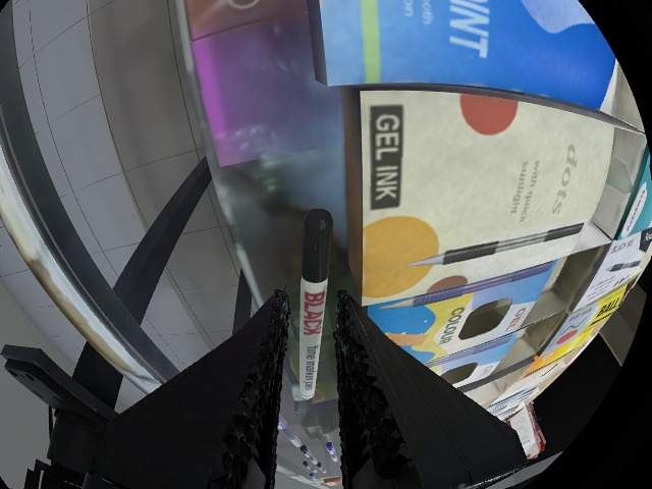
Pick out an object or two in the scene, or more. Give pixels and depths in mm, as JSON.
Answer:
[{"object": "colourful box", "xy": [439, 331], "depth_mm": 114}, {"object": "white marker", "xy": [309, 310], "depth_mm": 107}]

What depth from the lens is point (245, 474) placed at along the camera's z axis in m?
0.033

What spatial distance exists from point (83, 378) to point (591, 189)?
0.416 metres

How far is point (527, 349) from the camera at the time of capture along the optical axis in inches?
6.93

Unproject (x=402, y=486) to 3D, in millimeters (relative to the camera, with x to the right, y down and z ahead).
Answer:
(11, 35, 28)

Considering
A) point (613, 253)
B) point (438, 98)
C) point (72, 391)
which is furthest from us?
point (72, 391)

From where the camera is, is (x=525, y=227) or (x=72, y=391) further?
(x=72, y=391)

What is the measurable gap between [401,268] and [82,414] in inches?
11.67

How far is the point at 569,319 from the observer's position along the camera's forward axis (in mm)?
142

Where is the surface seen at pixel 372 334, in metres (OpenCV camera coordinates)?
(0.012, 0.022, 0.066)

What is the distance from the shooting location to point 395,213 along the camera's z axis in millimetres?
71

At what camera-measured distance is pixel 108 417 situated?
0.566 feet

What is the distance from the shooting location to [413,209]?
0.232 ft

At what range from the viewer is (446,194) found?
0.226 feet

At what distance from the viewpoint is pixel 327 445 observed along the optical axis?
269mm

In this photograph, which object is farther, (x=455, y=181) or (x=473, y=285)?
(x=473, y=285)
